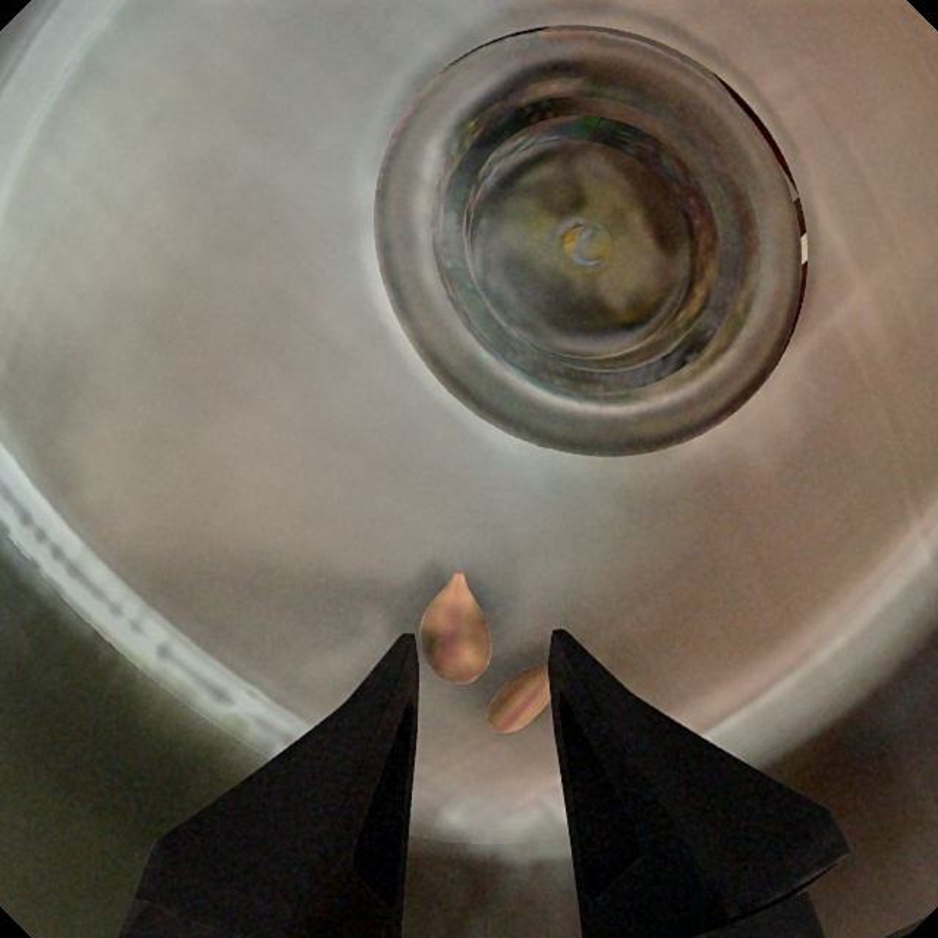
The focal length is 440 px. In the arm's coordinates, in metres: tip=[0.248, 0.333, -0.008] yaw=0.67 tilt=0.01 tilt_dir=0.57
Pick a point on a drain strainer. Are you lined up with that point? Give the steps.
Drain strainer: at (563, 181)
Where the gripper would land: (482, 636)
Error right in the image: about 0.027 m
Error up in the image: about 0.115 m
Image right, in the arm's axes = (cos(yaw), sin(yaw)) = (cos(0.67), sin(0.67)) = (0.784, 0.621)
Image up, in the arm's axes = (-sin(yaw), cos(yaw)) = (-0.621, 0.784)
Move = error right * image right + error up * image up = 0.027 * (0.784, 0.621) + 0.115 * (-0.621, 0.784) = (-0.050, 0.107) m
Goal = tip + move = (0.248, 0.333) + (-0.050, 0.107) = (0.198, 0.440) m
Length of the move = sqrt((-0.050)^2 + 0.107^2) = 0.118 m
Lined up (within 0.02 m)? 0.118 >= 0.02, so no
